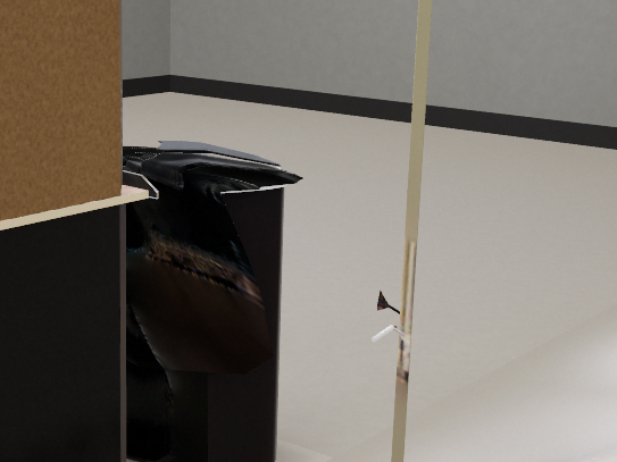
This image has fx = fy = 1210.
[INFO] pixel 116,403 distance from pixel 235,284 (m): 0.28
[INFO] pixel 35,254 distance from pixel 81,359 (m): 0.19
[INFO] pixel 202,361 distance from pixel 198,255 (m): 0.18
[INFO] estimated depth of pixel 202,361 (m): 1.98
